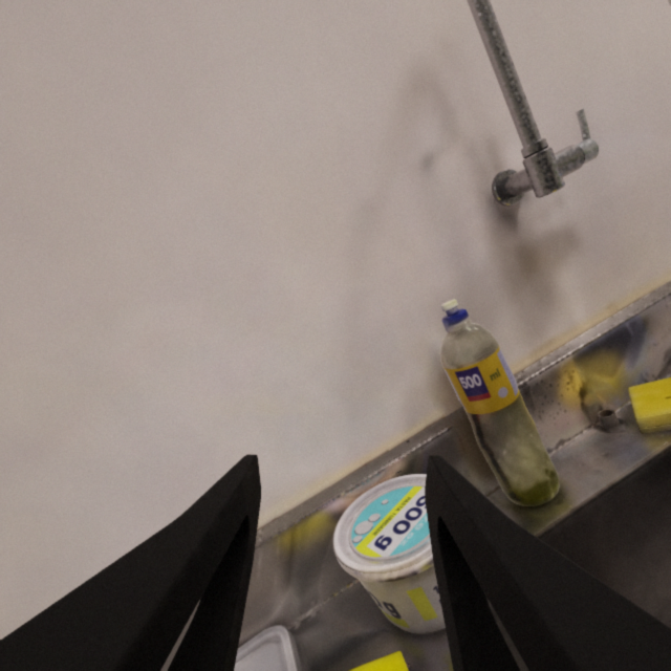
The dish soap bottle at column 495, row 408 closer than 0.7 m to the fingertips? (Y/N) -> Y
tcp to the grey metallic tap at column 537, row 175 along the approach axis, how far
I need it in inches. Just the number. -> 13.8
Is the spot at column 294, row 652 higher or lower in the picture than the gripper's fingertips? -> lower
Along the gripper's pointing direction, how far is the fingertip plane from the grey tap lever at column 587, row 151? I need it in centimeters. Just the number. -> 36.8
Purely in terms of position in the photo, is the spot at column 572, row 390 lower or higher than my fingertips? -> higher
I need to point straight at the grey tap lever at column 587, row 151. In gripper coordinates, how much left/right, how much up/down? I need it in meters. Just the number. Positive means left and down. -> [-0.237, -0.059]
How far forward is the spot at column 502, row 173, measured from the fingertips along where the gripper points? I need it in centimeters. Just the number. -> 40.9
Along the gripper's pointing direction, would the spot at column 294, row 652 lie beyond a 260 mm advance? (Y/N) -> N
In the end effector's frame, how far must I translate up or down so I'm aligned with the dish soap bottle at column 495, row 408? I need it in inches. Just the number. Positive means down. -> 6.3
